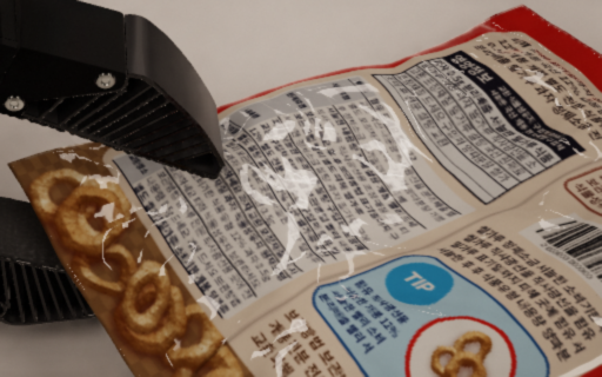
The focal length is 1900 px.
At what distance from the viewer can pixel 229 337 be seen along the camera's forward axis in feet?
1.76

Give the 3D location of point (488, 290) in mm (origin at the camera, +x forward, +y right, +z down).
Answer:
(547, 54, 29)

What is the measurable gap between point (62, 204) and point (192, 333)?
0.06 meters

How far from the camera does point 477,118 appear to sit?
2.019 ft

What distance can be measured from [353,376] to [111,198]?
94mm

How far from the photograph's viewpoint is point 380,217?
0.58 m

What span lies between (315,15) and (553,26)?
9.2 cm

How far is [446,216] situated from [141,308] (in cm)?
10.0

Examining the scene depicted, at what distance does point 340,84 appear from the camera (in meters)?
0.61

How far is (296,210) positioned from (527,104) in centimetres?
9.7

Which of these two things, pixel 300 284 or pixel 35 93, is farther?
pixel 300 284

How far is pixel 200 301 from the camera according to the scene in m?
0.54

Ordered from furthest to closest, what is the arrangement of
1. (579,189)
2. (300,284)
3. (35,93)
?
1. (579,189)
2. (300,284)
3. (35,93)

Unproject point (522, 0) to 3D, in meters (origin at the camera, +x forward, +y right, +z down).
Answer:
(0.710, 0.083, -0.070)

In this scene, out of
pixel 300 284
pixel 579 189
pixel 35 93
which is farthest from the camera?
pixel 579 189

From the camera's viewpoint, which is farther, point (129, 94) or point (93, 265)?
point (93, 265)

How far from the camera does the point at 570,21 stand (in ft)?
2.30

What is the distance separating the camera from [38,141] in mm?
653

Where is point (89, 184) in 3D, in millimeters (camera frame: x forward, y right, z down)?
(569, -63, -1)

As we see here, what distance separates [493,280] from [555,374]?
0.04 meters

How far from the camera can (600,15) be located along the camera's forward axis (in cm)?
70.3

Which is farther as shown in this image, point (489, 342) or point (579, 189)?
point (579, 189)

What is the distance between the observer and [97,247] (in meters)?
0.56
